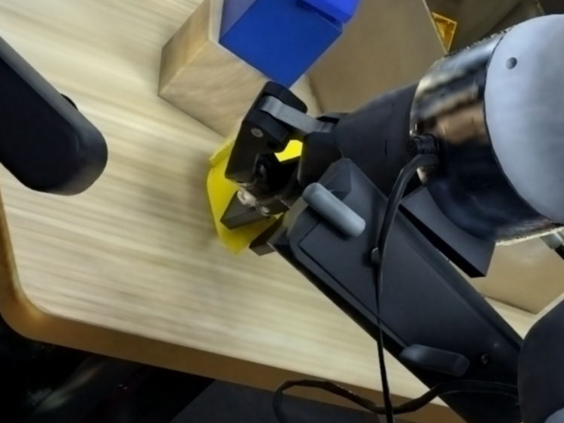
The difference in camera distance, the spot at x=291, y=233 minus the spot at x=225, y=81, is -11.6 in.
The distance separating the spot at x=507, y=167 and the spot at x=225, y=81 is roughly 12.7 in.
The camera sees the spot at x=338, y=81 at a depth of 39.8 in.
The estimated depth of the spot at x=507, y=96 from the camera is 23.3 in.
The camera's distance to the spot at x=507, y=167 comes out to 23.5 in.
